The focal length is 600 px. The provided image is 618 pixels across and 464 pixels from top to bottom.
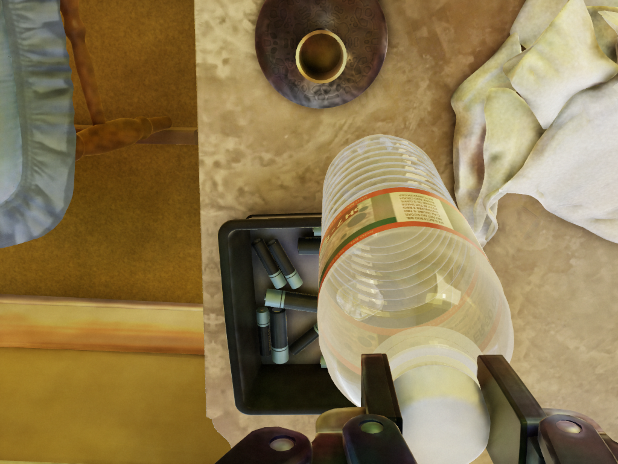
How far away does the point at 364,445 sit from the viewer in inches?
4.54

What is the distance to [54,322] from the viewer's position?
109.3 cm

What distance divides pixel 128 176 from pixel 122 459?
1.608 feet

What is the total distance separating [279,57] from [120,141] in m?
0.431

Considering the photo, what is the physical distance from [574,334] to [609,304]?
0.038 meters

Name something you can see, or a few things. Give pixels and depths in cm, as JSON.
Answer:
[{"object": "clear plastic bottle", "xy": [377, 193], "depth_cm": 23.2}, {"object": "battery", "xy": [261, 244], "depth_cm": 47.6}, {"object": "chair", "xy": [121, 136], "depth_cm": 79.4}]

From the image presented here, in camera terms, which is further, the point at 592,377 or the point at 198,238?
the point at 198,238

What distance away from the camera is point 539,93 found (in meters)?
0.366

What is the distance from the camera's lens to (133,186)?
1.085 m

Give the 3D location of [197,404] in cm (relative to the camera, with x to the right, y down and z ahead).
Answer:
(-17.0, 26.3, 92.2)

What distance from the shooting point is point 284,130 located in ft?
1.502

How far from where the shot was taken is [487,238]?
470mm

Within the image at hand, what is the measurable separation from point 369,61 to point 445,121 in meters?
0.075

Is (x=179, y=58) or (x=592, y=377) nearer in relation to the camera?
(x=592, y=377)

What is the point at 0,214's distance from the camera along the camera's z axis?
0.607m

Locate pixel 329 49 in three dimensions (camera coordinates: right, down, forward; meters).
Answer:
(0.012, -0.110, 0.365)

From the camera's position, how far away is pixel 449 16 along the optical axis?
42.4 centimetres

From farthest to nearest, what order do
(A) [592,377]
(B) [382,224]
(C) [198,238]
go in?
(C) [198,238] > (A) [592,377] > (B) [382,224]
